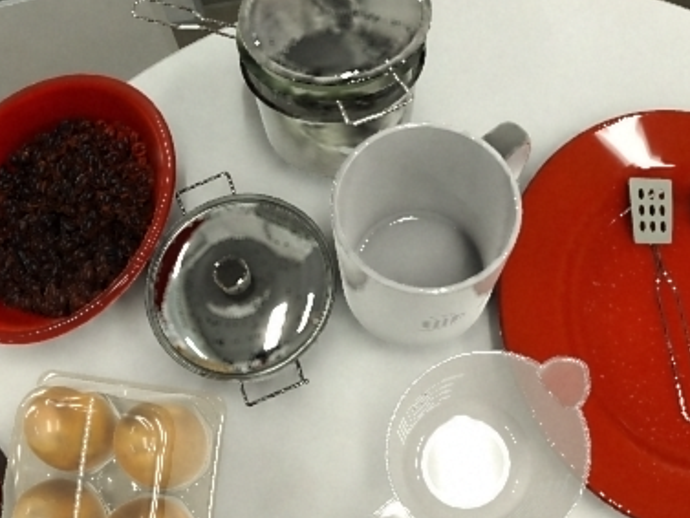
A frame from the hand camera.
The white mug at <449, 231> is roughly 3.0 inches across.
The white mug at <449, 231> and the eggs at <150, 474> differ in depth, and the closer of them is the eggs.
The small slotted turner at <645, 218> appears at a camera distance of 14.4 inches.
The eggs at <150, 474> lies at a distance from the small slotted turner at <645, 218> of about 11.8 inches.
